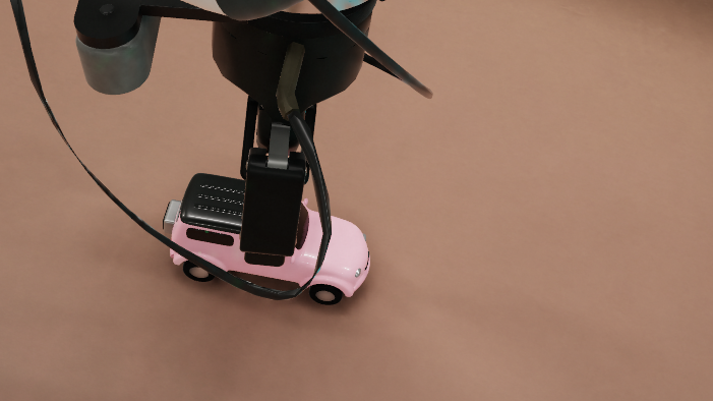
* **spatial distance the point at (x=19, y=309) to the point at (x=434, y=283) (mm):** 256
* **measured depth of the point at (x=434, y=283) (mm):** 713
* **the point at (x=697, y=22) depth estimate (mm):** 904
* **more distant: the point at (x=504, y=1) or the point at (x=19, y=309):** point at (x=504, y=1)
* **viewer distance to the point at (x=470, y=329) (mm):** 694
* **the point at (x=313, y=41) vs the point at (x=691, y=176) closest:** point at (x=313, y=41)
